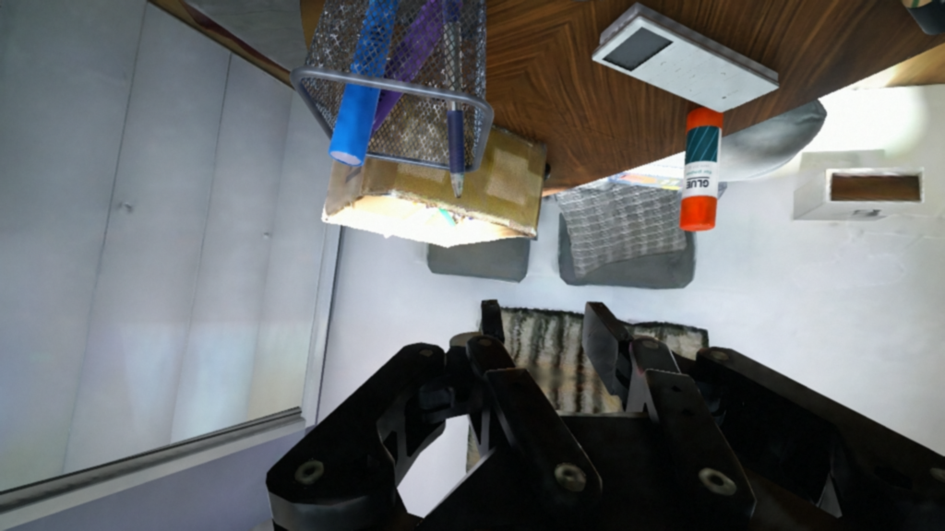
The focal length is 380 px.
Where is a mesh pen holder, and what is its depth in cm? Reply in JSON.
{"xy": [470, 11], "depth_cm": 25.0}
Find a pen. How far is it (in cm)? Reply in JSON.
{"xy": [455, 162], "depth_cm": 25.2}
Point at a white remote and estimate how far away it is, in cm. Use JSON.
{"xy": [699, 63], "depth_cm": 25.5}
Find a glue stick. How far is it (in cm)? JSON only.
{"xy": [702, 144], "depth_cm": 32.7}
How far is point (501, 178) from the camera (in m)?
0.41
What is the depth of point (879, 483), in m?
0.07
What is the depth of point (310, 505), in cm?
6.7
